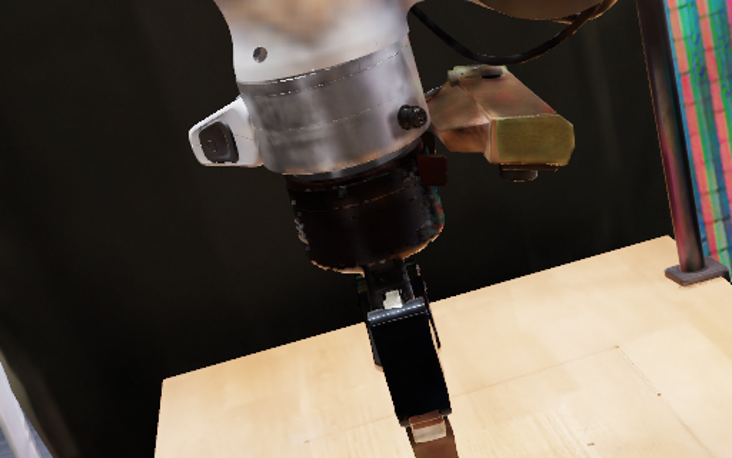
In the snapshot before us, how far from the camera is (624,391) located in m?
0.934

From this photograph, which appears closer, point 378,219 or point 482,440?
point 378,219

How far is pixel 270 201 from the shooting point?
1.227 meters

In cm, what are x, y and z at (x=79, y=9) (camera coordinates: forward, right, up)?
(114.7, -30.8, 23.5)

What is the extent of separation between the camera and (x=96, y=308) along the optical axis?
118.7 cm

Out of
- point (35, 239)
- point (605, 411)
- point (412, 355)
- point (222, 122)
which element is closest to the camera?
point (412, 355)

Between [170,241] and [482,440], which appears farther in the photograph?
[170,241]

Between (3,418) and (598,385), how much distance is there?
0.650 m

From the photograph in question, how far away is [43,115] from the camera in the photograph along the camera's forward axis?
1.162 metres

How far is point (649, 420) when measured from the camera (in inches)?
34.76

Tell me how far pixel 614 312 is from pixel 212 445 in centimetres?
42.0

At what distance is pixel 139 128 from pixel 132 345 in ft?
0.798

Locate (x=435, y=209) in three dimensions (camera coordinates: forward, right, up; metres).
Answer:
(0.532, 0.034, 0.010)

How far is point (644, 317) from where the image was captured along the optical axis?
1.055m

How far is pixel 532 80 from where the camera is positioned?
1300mm

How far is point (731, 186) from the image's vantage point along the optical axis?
4.899 ft

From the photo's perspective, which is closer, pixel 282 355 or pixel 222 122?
pixel 222 122

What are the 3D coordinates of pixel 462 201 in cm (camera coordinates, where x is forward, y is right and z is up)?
(130.1, 11.7, 3.4)

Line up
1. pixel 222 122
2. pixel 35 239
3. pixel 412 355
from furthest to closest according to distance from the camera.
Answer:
pixel 35 239 → pixel 222 122 → pixel 412 355

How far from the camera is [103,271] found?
1.188 m

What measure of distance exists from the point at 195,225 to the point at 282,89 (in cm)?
73.3

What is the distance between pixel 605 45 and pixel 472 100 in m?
0.850

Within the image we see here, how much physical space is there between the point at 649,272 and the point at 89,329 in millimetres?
616
